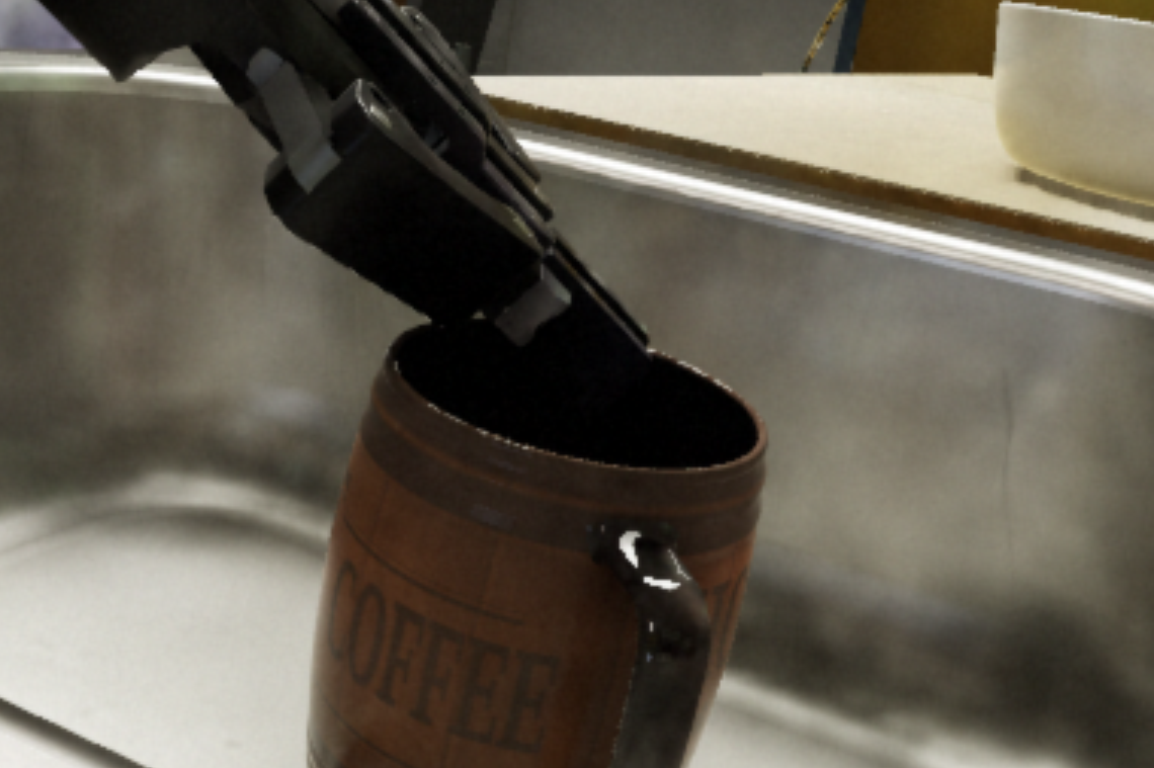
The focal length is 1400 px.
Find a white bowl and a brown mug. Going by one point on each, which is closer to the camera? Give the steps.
White bowl: pixel (1125, 110), depth ~ 52.7 cm
Brown mug: pixel (493, 766), depth ~ 28.5 cm
Compare the depths: 28.5 < 52.7
Answer: brown mug
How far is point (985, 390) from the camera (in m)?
0.417
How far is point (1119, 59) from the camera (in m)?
0.522
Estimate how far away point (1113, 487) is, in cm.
40.0
